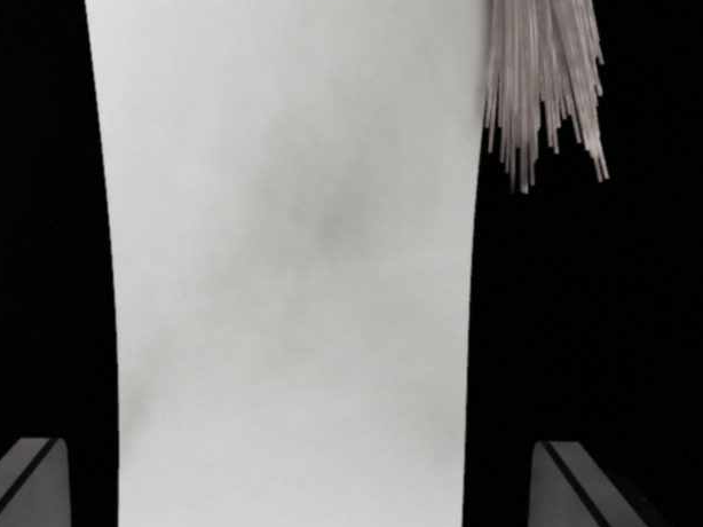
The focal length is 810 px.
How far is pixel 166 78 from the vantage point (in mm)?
143

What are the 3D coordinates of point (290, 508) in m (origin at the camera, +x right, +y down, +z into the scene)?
(-0.012, 0.047, 0.157)

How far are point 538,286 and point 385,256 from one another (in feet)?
0.098

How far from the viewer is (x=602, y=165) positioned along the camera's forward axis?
14.8 centimetres

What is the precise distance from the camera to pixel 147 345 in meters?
0.151

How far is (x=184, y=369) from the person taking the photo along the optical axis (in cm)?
15.2

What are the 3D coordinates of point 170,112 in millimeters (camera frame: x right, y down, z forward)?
(-32, -27, 144)

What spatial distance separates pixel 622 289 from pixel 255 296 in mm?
69

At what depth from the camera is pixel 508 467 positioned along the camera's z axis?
0.160 meters

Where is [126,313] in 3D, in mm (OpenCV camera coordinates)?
(-42, 9, 150)

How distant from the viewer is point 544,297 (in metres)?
0.155

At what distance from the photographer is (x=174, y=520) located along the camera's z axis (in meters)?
0.156

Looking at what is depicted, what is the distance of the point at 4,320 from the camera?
0.150 m

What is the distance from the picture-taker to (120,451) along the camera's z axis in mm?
153

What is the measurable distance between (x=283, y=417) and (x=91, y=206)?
5.3cm

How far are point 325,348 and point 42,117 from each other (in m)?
0.066

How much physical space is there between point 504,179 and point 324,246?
3.5 centimetres

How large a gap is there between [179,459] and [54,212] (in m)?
0.052
